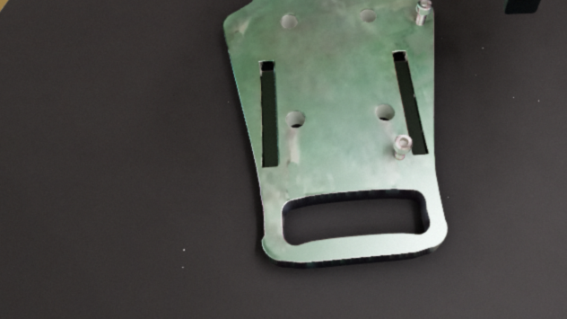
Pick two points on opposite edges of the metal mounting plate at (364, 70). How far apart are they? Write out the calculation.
Actual span ≈ 14.9 cm
Opposite edges: (245, 121), (434, 104)
Span in pixels = sqrt((434 - 245)^2 + (121 - 104)^2) = 190 px
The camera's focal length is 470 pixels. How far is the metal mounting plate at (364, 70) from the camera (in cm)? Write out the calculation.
Distance = focal length * actual span / span in pixels = 470 * 14.9 / 190 = 36.9 cm
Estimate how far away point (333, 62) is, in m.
0.391
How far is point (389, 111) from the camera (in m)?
0.377
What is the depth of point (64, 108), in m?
0.394
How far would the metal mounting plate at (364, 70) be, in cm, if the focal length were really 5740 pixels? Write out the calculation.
Distance = focal length * actual span / span in pixels = 5740 * 14.9 / 190 = 450.1 cm
